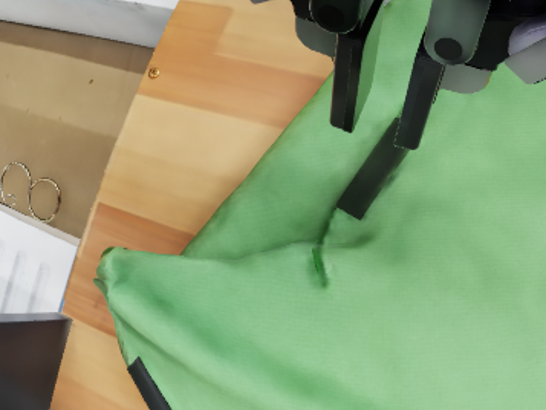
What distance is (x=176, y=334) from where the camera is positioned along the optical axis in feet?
0.648

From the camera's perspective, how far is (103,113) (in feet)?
1.206

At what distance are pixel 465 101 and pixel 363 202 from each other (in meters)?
0.067

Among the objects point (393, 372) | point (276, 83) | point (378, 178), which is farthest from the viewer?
point (276, 83)

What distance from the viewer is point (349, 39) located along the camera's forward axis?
11.4 cm

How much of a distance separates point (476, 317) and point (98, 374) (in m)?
0.177

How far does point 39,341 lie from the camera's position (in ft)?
0.703

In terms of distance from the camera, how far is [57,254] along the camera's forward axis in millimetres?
249

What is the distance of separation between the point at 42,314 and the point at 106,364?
0.128 ft

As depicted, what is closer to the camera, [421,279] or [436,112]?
[421,279]

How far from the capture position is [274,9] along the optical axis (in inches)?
9.90

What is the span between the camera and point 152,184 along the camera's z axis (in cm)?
24.4

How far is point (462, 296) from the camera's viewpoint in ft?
0.621

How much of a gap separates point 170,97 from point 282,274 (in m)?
0.119

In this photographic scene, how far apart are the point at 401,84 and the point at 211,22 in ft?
0.361

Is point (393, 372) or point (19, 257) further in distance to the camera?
point (19, 257)

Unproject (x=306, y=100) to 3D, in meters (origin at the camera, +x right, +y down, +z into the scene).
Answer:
(0.016, -0.050, 0.236)

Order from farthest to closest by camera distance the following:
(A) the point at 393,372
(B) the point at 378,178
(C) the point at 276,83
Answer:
(C) the point at 276,83 > (B) the point at 378,178 > (A) the point at 393,372

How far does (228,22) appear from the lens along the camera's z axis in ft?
0.839

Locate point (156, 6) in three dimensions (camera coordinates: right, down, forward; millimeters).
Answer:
(-75, -119, 287)

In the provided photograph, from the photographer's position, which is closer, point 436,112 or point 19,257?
point 436,112

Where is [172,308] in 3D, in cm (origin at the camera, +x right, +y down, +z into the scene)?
(-4.2, 4.2, 20.0)

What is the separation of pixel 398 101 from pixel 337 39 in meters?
0.111
